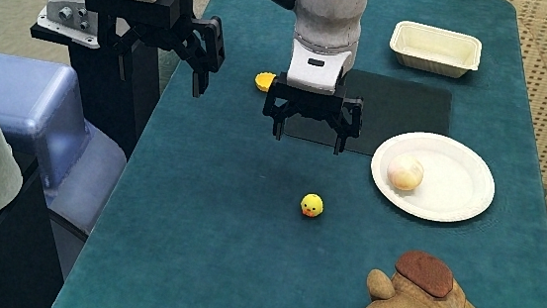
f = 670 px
**Which is closest to the camera between the yellow toy bird at [312, 204] and the point at [301, 133]?**
I'd say the yellow toy bird at [312, 204].

**Could you estimate how far the white tray at [411, 47] is from the camera?**
145.9 centimetres or so.

**Need depth of the point at [65, 78] from the camera.**
125.3 centimetres.

**Compare the point at [346, 9] with the point at [544, 274]: which one is closer to the camera?**
The point at [346, 9] is closest.

**How much distance lies between the yellow toy bird at [312, 204] and the white tray at [411, 47], point to point?**
About 56.0 centimetres, straight-line.

**quick q: the point at [108, 288] under 44 centimetres from the cam? Reply YES or NO.**
NO

